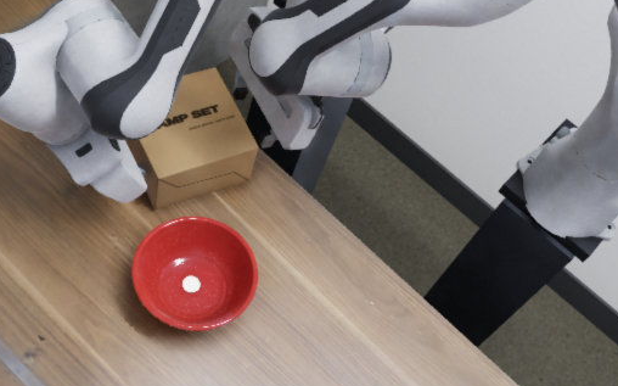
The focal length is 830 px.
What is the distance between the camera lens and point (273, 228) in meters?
1.196

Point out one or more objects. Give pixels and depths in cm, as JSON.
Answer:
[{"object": "red bowl", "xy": [158, 264], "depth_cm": 111.5}]

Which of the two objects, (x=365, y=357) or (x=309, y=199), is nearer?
(x=365, y=357)

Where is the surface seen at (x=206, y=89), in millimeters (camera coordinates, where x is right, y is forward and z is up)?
(-148, 1188, 149)

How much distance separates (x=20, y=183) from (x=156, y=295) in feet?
0.828

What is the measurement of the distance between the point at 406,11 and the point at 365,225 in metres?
1.458

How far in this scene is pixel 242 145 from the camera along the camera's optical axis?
1153 millimetres

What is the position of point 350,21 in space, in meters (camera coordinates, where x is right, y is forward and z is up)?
(0.044, 0.868, 0.180)

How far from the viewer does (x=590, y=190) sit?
1.204 meters

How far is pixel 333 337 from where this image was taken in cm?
112.8

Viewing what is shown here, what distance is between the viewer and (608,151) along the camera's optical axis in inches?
44.87

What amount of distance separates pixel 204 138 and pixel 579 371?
1453 mm

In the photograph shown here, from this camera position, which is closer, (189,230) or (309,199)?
(189,230)

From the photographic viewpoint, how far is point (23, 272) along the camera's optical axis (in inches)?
42.46

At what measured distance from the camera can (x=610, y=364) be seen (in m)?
2.214

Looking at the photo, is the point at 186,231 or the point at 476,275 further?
the point at 476,275

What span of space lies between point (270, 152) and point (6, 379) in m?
0.813

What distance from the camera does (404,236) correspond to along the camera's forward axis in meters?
2.281
